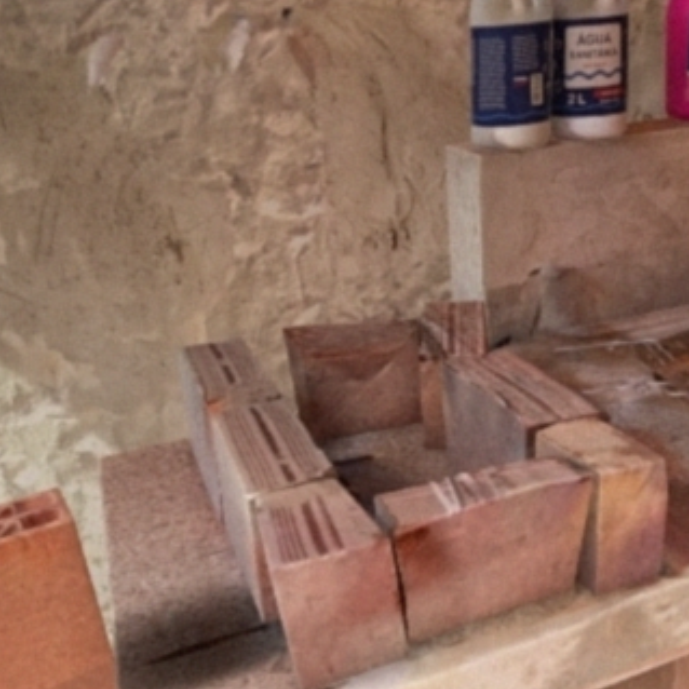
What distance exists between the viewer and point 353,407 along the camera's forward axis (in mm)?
1085

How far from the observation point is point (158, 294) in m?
1.727

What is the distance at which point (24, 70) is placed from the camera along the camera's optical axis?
1.560m

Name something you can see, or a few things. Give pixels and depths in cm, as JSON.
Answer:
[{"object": "brick", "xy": [441, 554], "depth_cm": 69.5}]

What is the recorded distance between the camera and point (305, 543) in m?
0.662

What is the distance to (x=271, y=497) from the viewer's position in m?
0.723

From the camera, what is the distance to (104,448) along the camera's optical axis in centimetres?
179.6

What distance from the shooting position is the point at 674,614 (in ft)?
2.551

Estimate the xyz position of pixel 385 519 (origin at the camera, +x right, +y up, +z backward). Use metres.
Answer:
(0.033, -0.138, -0.698)

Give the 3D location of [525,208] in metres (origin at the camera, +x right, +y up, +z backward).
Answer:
(0.251, 0.182, -1.246)

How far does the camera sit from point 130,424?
1.793 m

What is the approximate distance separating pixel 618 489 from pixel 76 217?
119.8 centimetres
